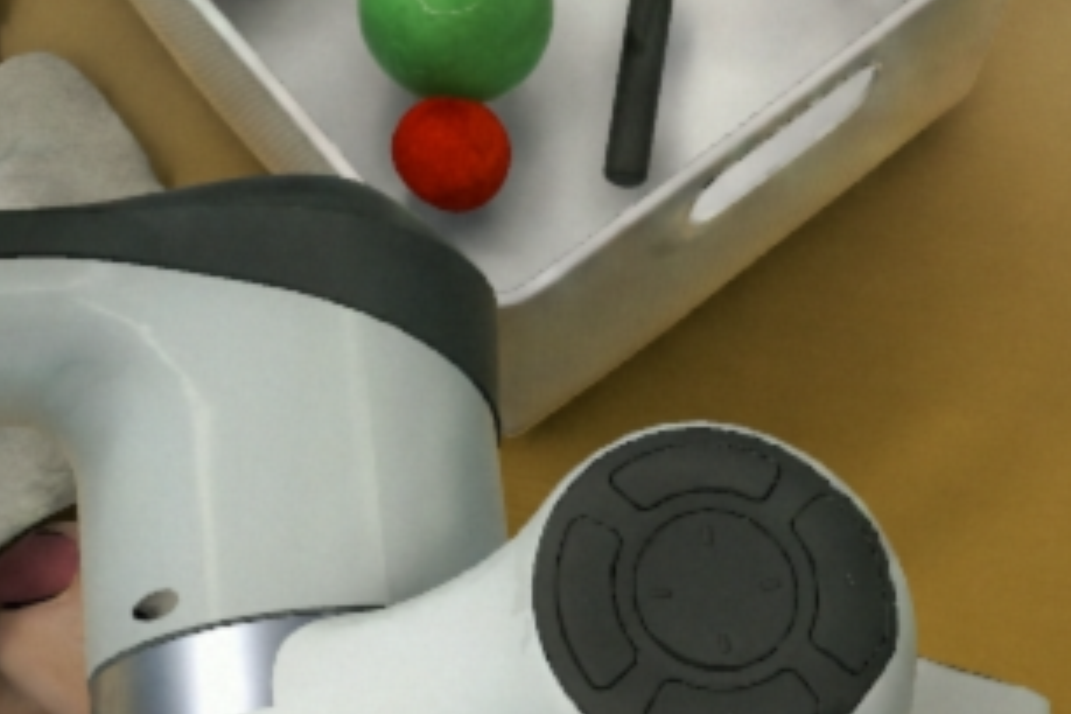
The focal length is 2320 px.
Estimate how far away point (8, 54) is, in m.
1.009
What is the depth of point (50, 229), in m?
0.489
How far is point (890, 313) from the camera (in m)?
0.957
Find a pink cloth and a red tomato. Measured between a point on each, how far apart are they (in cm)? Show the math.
Pink cloth: at (8, 572), depth ≈ 89.2 cm
Red tomato: at (432, 155), depth ≈ 93.4 cm
Gap in the image plane ≈ 23.0 cm
Depth gap = 93.4 - 89.2 = 4.2 cm
Total distance = sqrt(gap in the image plane^2 + depth gap^2) = sqrt(23.0^2 + 4.2^2) = 23.4 cm
